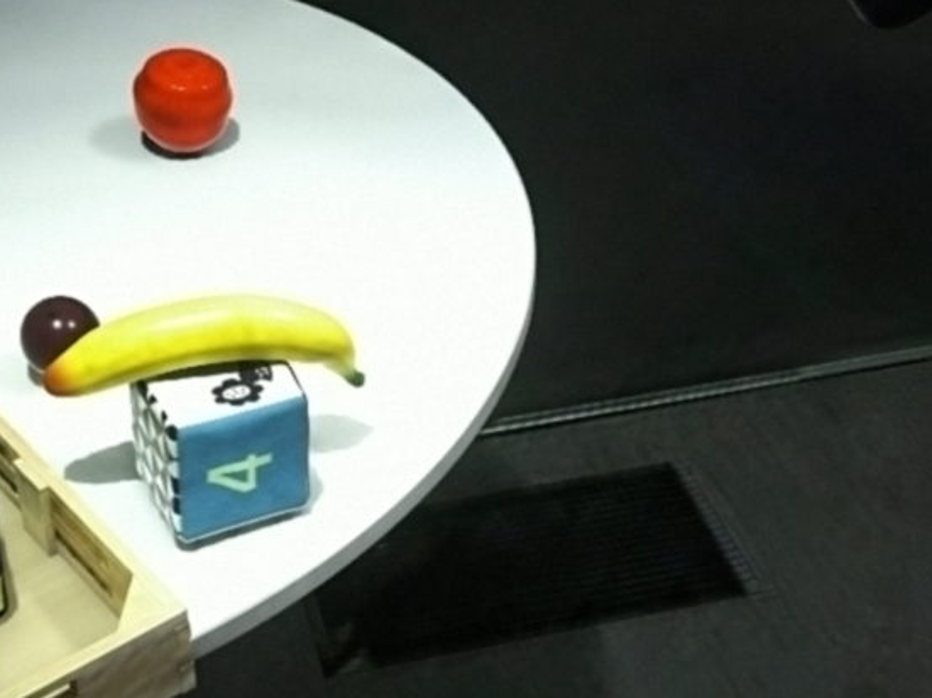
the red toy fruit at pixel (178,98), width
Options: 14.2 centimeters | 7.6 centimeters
7.6 centimeters
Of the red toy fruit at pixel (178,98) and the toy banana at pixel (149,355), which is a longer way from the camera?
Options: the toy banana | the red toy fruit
the red toy fruit
